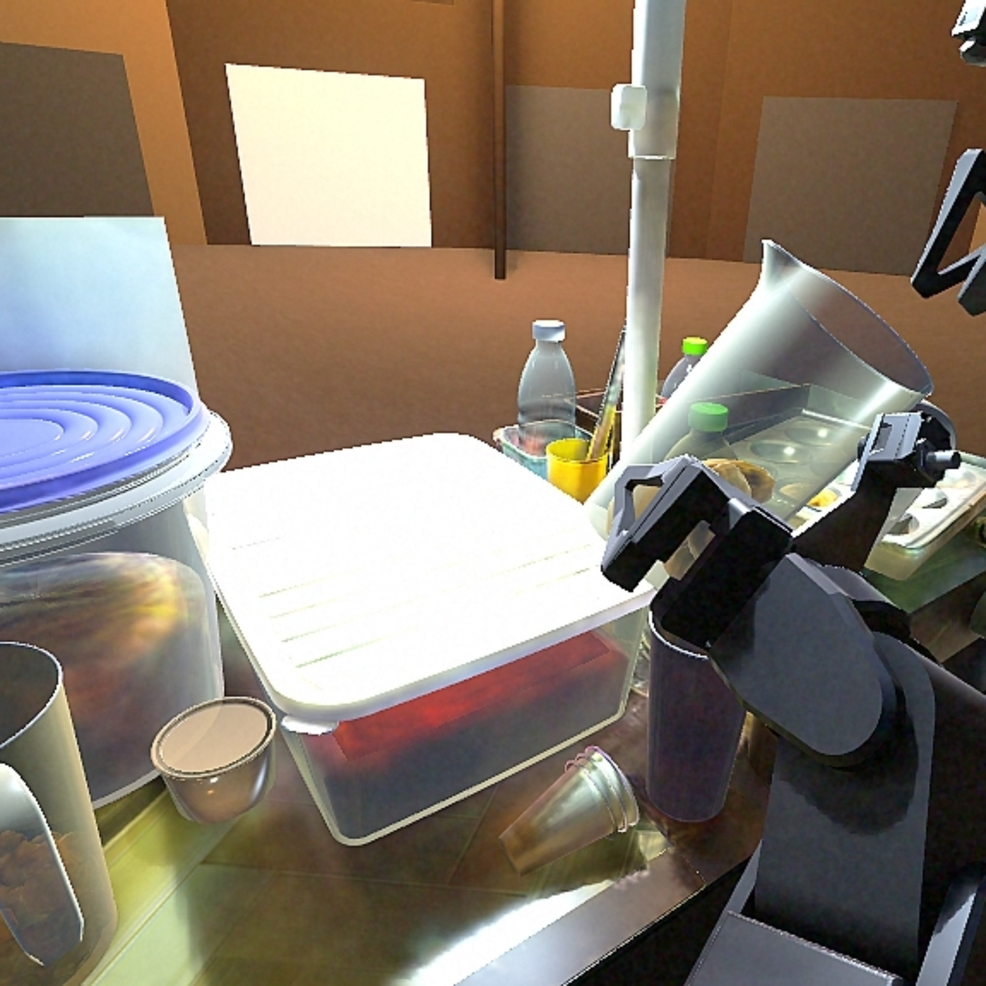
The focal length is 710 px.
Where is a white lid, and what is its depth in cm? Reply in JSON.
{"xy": [380, 588], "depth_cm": 51.7}
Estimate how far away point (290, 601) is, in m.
0.493
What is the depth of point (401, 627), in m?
0.472
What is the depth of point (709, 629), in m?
0.316
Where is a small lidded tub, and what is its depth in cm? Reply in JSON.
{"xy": [214, 736], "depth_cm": 49.4}
